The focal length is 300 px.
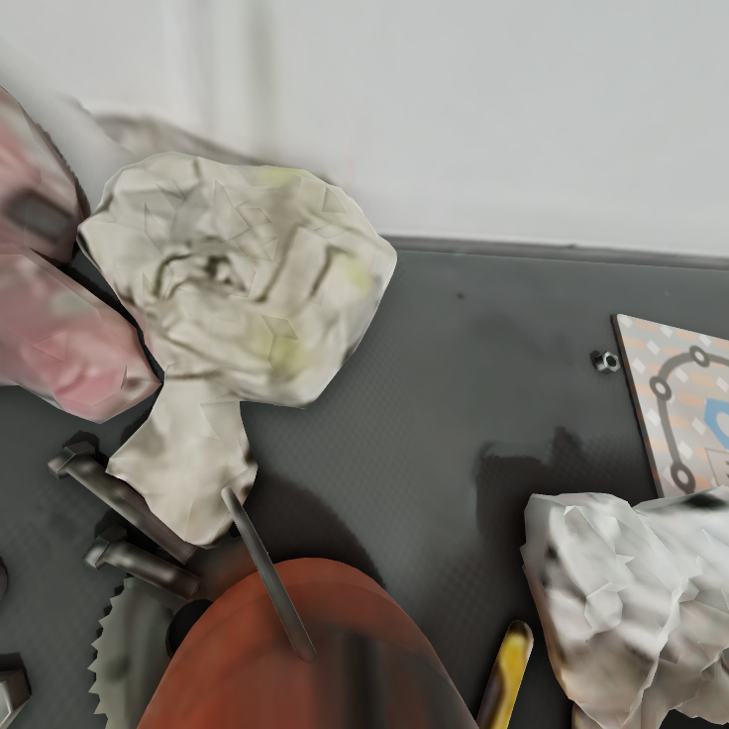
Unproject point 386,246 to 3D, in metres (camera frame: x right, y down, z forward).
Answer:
(0.010, -0.055, 0.137)

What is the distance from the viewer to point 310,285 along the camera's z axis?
4.56 inches

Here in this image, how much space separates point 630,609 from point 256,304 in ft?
0.55

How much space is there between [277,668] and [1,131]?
17.3cm

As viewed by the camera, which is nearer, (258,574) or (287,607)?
(287,607)

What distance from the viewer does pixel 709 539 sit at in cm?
11.1

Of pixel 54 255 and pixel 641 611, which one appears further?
pixel 54 255

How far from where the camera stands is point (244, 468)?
0.11 m

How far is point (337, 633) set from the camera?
0.225 feet

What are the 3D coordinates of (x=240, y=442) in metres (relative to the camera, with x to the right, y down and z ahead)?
(-0.049, 0.030, 0.114)

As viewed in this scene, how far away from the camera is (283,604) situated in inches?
2.67

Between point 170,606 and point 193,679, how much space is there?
0.168ft

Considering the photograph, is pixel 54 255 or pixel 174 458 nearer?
pixel 174 458

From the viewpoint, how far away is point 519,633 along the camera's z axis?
0.12 meters

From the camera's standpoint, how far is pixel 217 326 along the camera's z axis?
109 mm

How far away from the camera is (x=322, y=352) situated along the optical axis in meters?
0.12

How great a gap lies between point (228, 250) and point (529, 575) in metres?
0.18

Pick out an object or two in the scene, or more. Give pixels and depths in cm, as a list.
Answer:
- bolt (106, 553): 10.0 cm
- cream dirty rag (259, 241): 11.2 cm
- white crumpled tissue (637, 613): 10.1 cm
- yellow handled pliers (491, 705): 11.2 cm
